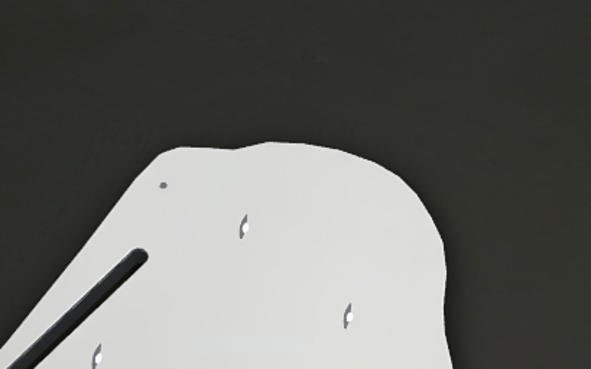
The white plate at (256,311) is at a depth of 91.9cm.
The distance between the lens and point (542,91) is 100.5cm.
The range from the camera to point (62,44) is 102.1cm.
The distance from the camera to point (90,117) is 99.6cm.
